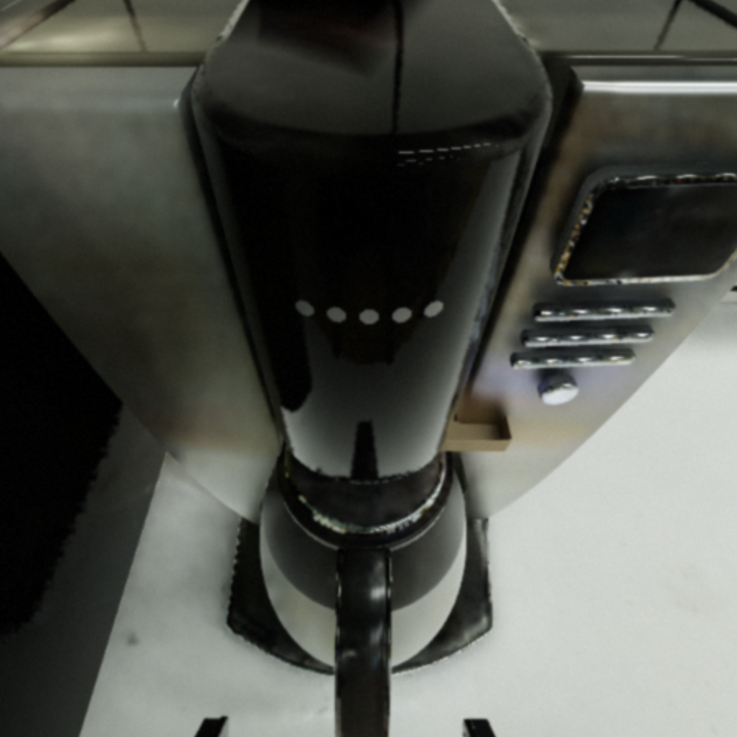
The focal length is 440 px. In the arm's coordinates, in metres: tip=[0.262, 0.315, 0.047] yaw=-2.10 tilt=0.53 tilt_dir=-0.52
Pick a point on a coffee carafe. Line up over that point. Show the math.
Coffee carafe: at (330, 577)
Spot straight below the gripper: (349, 729)
Offset right in the picture: about -0.010 m
Offset up in the picture: about 0.055 m
Picture right, in the arm's axes = (cos(yaw), sin(yaw)) = (cos(-2.10), sin(-2.10)) = (-0.505, -0.863)
Picture up, in the arm's axes = (-sin(yaw), cos(yaw)) = (0.863, -0.505)
Move = offset right * picture right + offset up * picture up = -0.010 * (-0.505, -0.863) + 0.055 * (0.863, -0.505) = (0.053, -0.019) m
New position = tip + move = (0.262, 0.315) + (0.053, -0.019) = (0.315, 0.296) m
Distance to move = sqrt(0.053^2 + (-0.019)^2) = 0.056 m
Lined up before moving (within 0.02 m)? 0.056 >= 0.02, so no
